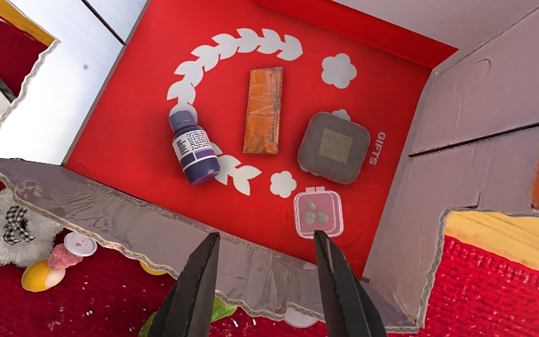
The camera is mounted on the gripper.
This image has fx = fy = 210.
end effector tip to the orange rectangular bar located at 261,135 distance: 0.092 metres.
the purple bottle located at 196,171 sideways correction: Left: 0.052 metres.
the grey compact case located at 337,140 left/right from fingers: Right: 0.054 metres.
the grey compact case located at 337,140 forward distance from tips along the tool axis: 0.078 metres.
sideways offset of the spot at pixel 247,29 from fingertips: Left: 0.020 metres.
